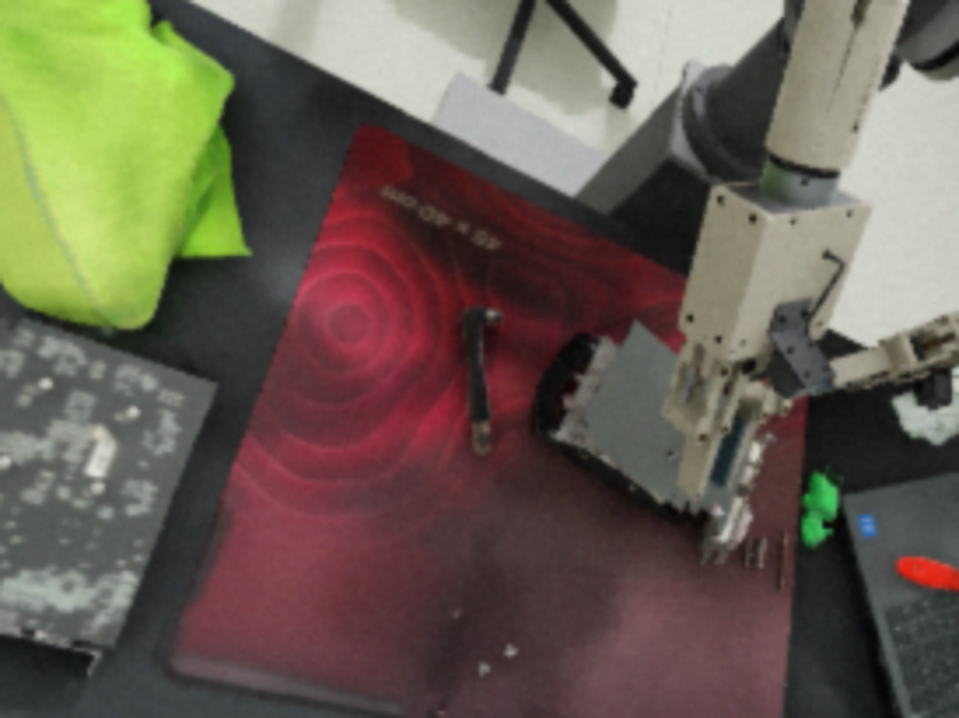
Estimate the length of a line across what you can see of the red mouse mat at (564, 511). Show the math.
Real span ≈ 43.6 cm
Opposite edges: (259, 398), (790, 595)
Span in pixels = √((790 - 259)² + (595 - 398)²) = 566 px
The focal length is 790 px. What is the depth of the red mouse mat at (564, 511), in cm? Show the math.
Depth = focal length · real span / span in pixels = 790 · 43.6 / 566 = 60.9 cm
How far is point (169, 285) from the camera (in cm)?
48.9
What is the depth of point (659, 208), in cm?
89.8
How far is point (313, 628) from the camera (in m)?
0.477
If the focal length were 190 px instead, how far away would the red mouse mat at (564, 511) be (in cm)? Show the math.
Depth = focal length · real span / span in pixels = 190 · 43.6 / 566 = 14.6 cm
